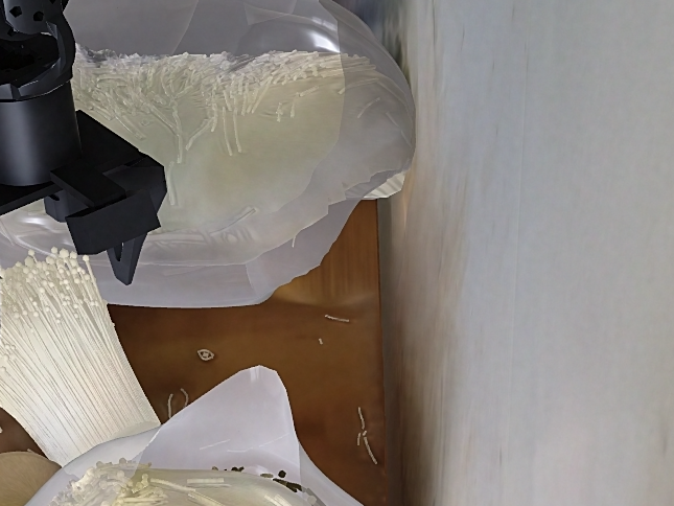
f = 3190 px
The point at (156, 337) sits 2.0 m from the camera.
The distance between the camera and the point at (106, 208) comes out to 1.7 m.
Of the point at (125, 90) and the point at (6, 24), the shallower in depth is the point at (6, 24).
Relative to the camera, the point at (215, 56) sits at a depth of 2.1 m.
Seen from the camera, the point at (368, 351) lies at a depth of 2.0 m.
